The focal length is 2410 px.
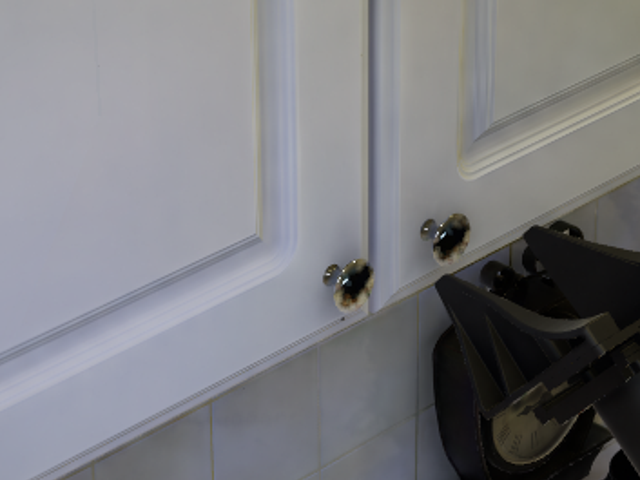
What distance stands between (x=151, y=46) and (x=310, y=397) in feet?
2.380

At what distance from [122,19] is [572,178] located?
0.396 metres

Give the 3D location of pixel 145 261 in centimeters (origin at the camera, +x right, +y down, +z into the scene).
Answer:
(-8.5, 1.1, 117.8)

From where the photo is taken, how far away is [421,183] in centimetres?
131.7

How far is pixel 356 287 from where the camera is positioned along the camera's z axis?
127.0cm

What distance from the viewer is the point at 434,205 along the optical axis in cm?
133.2

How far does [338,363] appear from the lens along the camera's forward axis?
6.012 feet

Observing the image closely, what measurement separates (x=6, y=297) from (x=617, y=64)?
1.500 feet

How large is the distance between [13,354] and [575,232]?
2.905ft

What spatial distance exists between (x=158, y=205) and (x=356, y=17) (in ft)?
0.493

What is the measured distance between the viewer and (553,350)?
1.229 metres

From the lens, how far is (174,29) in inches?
44.87

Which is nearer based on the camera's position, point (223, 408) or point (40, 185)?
point (40, 185)

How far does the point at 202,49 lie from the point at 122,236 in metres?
0.098

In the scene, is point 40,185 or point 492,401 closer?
point 40,185

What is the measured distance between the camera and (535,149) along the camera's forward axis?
4.541 ft

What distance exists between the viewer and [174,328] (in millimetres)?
1209

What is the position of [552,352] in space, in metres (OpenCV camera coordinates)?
(0.119, 0.058, 1.229)

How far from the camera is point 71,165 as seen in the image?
1.119m

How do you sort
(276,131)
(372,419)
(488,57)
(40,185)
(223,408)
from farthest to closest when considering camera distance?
(372,419)
(223,408)
(488,57)
(276,131)
(40,185)

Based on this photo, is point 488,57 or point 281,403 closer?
point 488,57

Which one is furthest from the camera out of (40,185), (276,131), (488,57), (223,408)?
(223,408)

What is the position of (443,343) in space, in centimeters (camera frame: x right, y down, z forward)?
(9.7, 8.2, 189.8)
